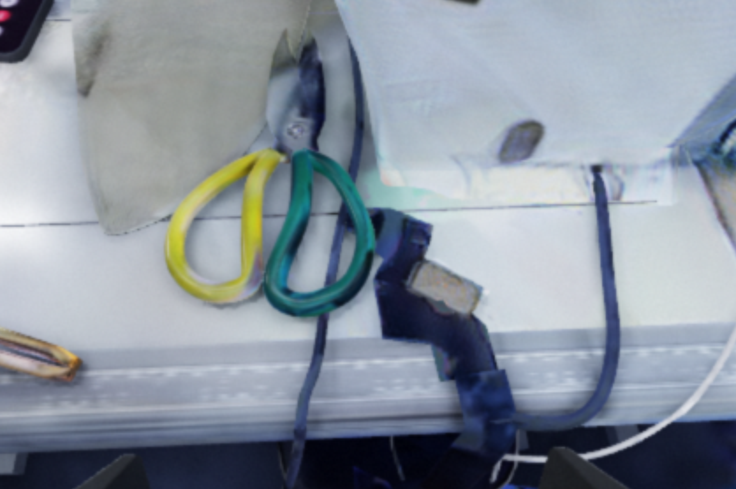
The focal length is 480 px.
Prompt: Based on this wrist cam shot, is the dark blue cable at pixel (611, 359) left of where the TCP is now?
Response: no

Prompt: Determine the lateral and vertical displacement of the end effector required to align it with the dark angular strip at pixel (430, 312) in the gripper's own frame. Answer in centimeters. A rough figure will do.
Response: right 5 centimeters, down 6 centimeters

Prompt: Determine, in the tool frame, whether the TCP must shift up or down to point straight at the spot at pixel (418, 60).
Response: up

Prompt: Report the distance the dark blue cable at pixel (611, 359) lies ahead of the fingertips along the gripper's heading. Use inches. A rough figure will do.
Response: 6 inches

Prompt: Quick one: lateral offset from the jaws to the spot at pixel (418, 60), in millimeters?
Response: right 36 millimeters

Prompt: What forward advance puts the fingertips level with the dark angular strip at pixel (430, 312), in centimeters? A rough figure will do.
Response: 16 centimeters

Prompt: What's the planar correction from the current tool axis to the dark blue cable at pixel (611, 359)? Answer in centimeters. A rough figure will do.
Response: right 14 centimeters, down 8 centimeters

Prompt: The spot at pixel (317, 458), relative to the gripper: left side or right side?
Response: left

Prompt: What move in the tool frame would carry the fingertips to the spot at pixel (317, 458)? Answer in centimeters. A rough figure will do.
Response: left 2 centimeters, down 24 centimeters, forward 23 centimeters

